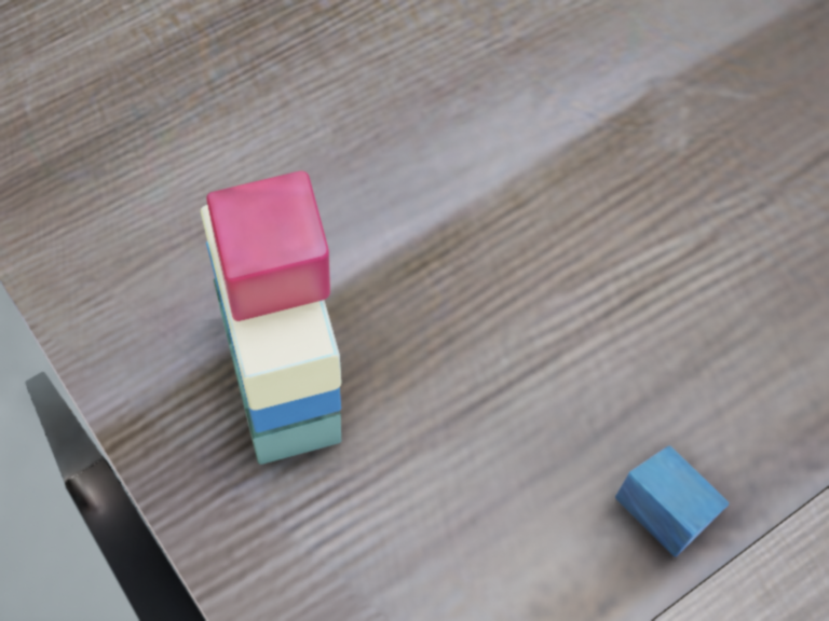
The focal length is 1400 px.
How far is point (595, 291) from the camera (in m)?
0.523
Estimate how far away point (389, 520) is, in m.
0.486
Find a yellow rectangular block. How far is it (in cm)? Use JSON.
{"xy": [273, 370], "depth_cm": 41.1}
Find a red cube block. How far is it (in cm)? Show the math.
Position in the image: (254, 246)
Edge pixels: (256, 181), (286, 309)
Apparent size = √((286 − 256)² + (309 − 181)²) = 131 px
Real size ≈ 4.0 cm
Depth = focal length × real size / apparent size = 1400 × 4.0 / 131 = 42.7 cm
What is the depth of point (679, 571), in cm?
48.1
